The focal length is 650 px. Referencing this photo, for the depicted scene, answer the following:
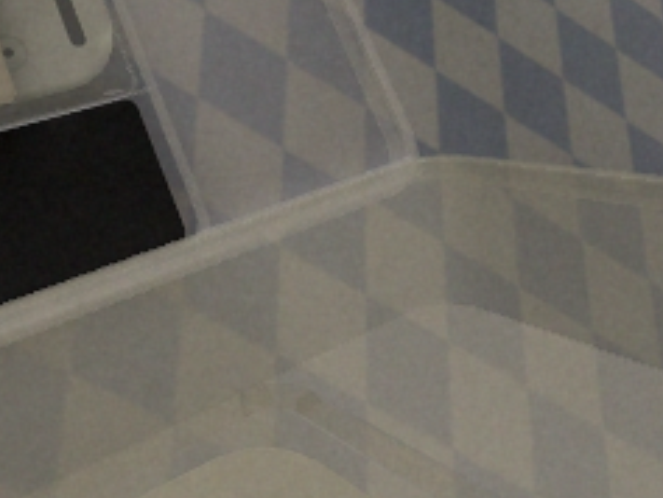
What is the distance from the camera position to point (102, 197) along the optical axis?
0.543 ft

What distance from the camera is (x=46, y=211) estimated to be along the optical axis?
0.16 m

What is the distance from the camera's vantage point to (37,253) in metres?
0.15

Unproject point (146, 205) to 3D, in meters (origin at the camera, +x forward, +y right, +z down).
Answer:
(0.173, -0.055, -0.011)

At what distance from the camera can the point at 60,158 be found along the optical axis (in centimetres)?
16.0

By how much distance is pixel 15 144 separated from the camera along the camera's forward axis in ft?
0.50

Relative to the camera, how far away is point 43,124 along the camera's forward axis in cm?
15.9

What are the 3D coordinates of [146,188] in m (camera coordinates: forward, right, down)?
(0.173, -0.055, -0.016)

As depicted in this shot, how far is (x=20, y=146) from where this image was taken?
0.15m

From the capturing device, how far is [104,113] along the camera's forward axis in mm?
170

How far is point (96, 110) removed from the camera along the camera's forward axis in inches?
6.63
